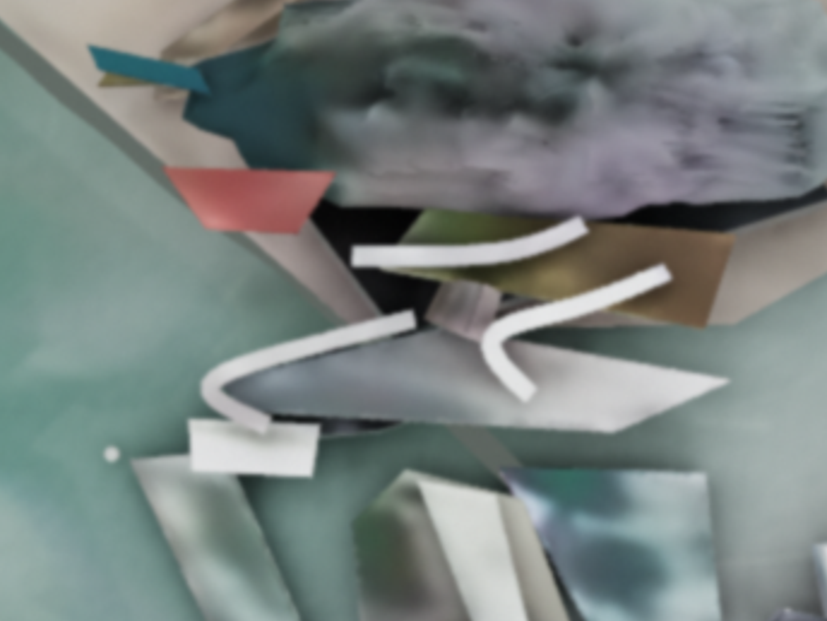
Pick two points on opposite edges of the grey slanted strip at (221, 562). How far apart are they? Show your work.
Real size ≈ 3.7 cm
Edges: (186, 579), (266, 542)
Apparent size = √((266 - 186)² + (579 - 542)²) = 88 px
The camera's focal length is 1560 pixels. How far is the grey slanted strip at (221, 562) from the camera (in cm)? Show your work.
Depth = focal length × real size / apparent size = 1560 × 3.7 / 88 = 65.6 cm
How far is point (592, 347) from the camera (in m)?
0.695
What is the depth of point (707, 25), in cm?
65.2
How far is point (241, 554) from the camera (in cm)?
66.8
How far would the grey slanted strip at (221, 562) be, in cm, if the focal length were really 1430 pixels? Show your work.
Depth = focal length × real size / apparent size = 1430 × 3.7 / 88 = 60.1 cm
